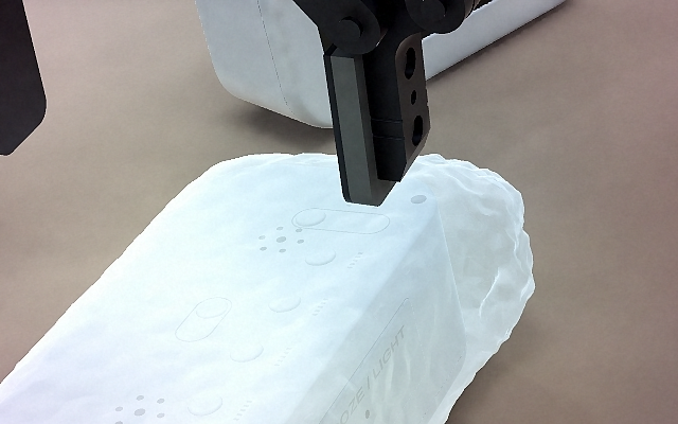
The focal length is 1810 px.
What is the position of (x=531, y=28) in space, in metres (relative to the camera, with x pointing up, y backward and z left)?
(0.064, -0.626, -0.067)

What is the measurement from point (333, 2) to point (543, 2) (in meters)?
0.29

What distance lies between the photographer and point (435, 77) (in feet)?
1.99

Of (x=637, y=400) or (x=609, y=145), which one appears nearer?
(x=637, y=400)

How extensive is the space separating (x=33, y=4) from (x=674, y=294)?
369mm

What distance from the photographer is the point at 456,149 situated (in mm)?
560

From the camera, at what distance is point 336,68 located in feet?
1.17

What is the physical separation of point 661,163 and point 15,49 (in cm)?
20.5

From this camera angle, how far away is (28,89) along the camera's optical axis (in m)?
0.42

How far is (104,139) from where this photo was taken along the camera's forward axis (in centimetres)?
62.1

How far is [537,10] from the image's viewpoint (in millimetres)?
628

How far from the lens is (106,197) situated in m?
0.58

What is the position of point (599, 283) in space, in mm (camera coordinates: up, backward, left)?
(-19, -479, -69)

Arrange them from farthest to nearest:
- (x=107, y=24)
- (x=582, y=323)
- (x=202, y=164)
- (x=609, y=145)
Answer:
(x=107, y=24) → (x=202, y=164) → (x=609, y=145) → (x=582, y=323)

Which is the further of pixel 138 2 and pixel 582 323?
pixel 138 2

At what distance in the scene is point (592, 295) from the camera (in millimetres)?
475

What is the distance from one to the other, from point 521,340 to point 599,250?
0.145 feet

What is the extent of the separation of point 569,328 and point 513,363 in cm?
1.9

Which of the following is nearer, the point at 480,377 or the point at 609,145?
the point at 480,377

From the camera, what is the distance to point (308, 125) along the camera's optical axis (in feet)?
1.96

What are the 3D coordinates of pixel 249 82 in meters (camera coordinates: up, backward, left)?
(0.042, -0.588, 0.029)

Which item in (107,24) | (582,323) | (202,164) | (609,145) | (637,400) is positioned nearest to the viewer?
(637,400)

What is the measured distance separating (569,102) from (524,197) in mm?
58
